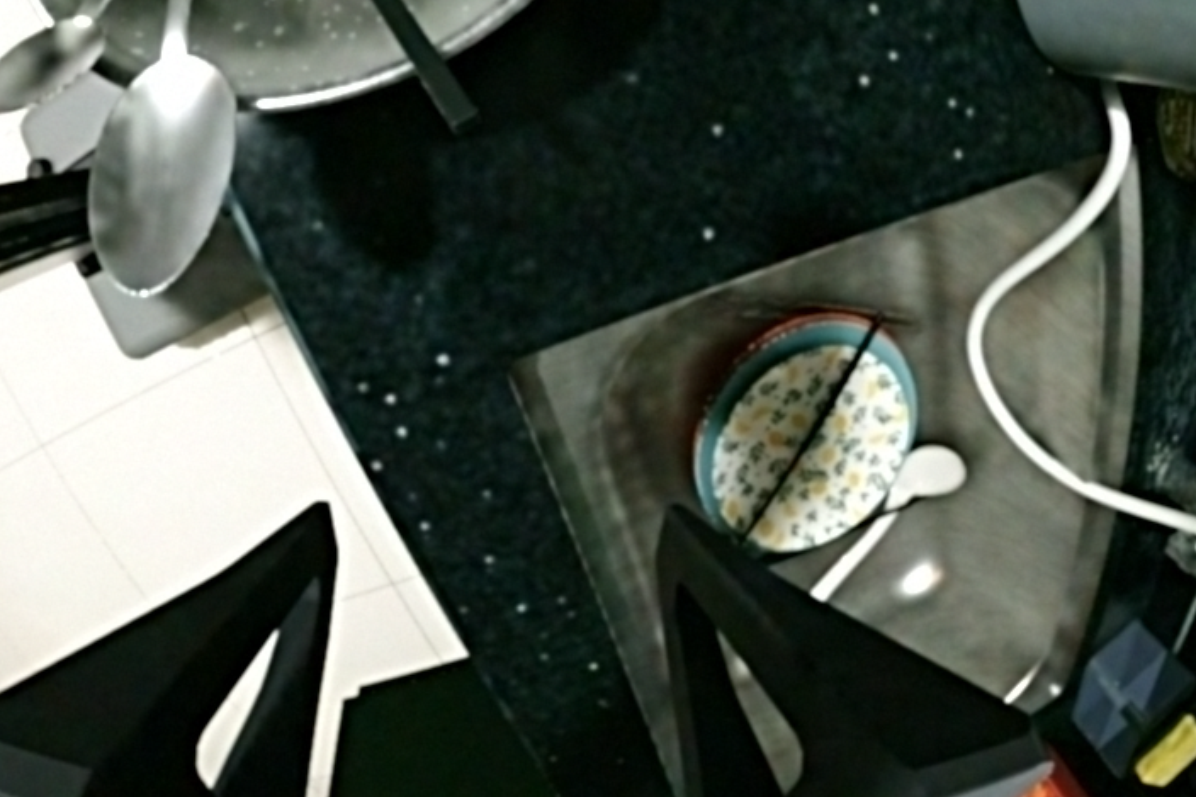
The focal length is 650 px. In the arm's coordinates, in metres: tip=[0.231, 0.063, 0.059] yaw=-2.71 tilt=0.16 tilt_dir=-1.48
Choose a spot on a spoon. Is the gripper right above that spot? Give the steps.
Spoon: at (51, 53)
Where the gripper would land: (477, 319)
Gap right in the image: about -0.122 m
Gap up in the image: about 0.103 m
Image right, in the arm's axes = (cos(yaw), sin(yaw)) = (cos(-2.71), sin(-2.71)) = (-0.908, -0.418)
Image up, in the arm's axes = (-sin(yaw), cos(yaw)) = (0.418, -0.908)
Move = gap right * image right + gap up * image up = -0.122 * (-0.908, -0.418) + 0.103 * (0.418, -0.908) = (0.154, -0.043) m
Target = tip + move = (0.231, 0.063) + (0.154, -0.043) = (0.385, 0.020) m
Length of the move = sqrt(0.154^2 + (-0.043)^2) = 0.160 m
Lined up (within 0.02 m)? 0.160 >= 0.02, so no
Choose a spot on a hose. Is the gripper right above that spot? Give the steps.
Hose: at (1077, 223)
Where the gripper would land: (477, 319)
Gap right in the image: about 0.351 m
Gap up in the image: about 0.069 m
Image right, in the arm's axes = (cos(yaw), sin(yaw)) = (cos(-2.71), sin(-2.71)) = (-0.908, -0.418)
Image up, in the arm's axes = (-sin(yaw), cos(yaw)) = (0.418, -0.908)
Move = gap right * image right + gap up * image up = 0.351 * (-0.908, -0.418) + 0.069 * (0.418, -0.908) = (-0.290, -0.209) m
Target = tip + move = (0.231, 0.063) + (-0.290, -0.209) = (-0.059, -0.146) m
Length of the move = sqrt((-0.290)^2 + (-0.209)^2) = 0.357 m
Lined up (within 0.02 m)? 0.357 >= 0.02, so no
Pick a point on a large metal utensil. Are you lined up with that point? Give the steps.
Large metal utensil: at (192, 131)
Where the gripper would land: (477, 319)
Gap right in the image: about -0.077 m
Gap up in the image: about 0.074 m
Image right, in the arm's axes = (cos(yaw), sin(yaw)) = (cos(-2.71), sin(-2.71)) = (-0.908, -0.418)
Image up, in the arm's axes = (-sin(yaw), cos(yaw)) = (0.418, -0.908)
Move = gap right * image right + gap up * image up = -0.077 * (-0.908, -0.418) + 0.074 * (0.418, -0.908) = (0.101, -0.035) m
Target = tip + move = (0.231, 0.063) + (0.101, -0.035) = (0.332, 0.028) m
Length of the move = sqrt(0.101^2 + (-0.035)^2) = 0.107 m
Lined up (within 0.02 m)? 0.107 >= 0.02, so no
